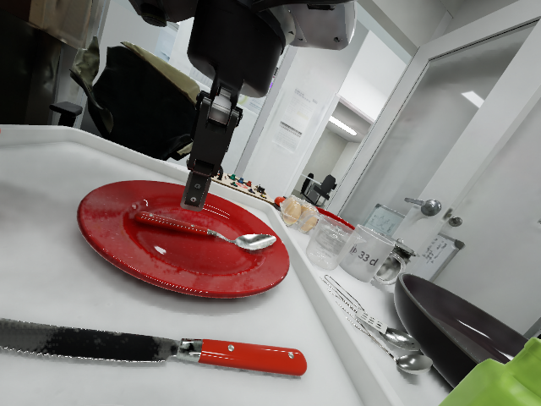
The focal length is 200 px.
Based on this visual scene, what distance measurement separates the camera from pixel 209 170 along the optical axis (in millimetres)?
164

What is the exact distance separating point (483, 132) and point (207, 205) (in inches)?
51.61

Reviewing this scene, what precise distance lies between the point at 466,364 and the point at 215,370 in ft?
0.849

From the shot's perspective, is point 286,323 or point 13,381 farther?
point 286,323

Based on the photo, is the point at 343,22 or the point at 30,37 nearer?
the point at 343,22

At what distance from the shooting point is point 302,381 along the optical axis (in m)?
0.152

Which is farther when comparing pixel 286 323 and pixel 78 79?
pixel 78 79

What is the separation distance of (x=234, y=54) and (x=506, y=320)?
137.0cm

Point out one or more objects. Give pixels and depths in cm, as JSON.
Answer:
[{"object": "spoon", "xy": [248, 243], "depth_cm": 30.8}, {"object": "knife", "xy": [68, 340], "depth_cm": 10.9}, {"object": "clear measuring cup", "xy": [335, 243], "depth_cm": 34.5}, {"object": "slotted turner", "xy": [383, 329], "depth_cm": 26.0}, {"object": "small steel ladle", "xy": [417, 364], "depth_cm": 22.3}]

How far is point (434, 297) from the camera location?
1.360ft

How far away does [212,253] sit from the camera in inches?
9.68

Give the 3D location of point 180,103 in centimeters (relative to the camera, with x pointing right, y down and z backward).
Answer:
(-56.9, -62.8, -123.6)

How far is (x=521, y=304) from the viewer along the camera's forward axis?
0.804m

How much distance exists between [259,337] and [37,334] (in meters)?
0.140

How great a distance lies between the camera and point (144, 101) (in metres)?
1.120

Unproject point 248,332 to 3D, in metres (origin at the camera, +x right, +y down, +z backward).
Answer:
(-0.019, 0.113, -0.170)

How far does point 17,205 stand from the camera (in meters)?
0.182

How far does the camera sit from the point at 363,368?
166mm
